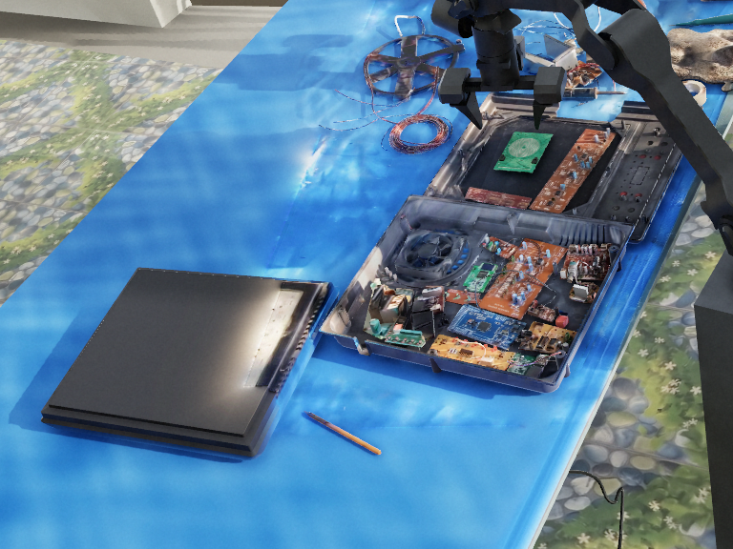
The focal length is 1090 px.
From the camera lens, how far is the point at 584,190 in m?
1.636

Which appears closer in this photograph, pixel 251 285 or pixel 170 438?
pixel 170 438

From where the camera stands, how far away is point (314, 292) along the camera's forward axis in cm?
156.3

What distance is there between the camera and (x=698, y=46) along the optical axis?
179.9 centimetres

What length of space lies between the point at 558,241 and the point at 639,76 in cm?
31.2

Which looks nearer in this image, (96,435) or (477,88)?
(96,435)

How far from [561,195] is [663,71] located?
333 millimetres

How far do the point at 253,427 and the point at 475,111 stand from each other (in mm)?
614

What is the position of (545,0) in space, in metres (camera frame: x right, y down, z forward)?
(0.230, -0.352, 1.399)

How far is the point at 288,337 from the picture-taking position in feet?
4.953

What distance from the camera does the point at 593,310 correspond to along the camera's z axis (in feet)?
4.616

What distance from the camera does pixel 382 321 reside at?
1537 millimetres

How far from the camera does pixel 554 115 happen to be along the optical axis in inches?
70.60

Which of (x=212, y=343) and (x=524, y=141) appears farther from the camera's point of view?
(x=524, y=141)

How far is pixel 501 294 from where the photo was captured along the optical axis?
1.517 metres

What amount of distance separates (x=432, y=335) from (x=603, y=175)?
386 millimetres

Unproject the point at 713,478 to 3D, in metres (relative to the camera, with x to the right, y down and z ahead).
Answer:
(0.532, 0.314, 1.677)
